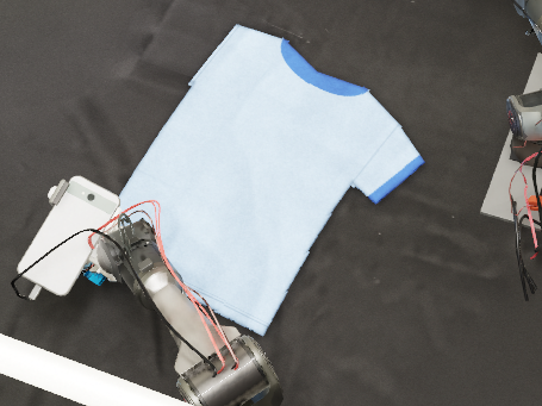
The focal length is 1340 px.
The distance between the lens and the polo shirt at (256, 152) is 7 feet.
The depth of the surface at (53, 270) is 6 feet.
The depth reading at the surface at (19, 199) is 7 feet.
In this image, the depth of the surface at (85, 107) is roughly 7 feet.
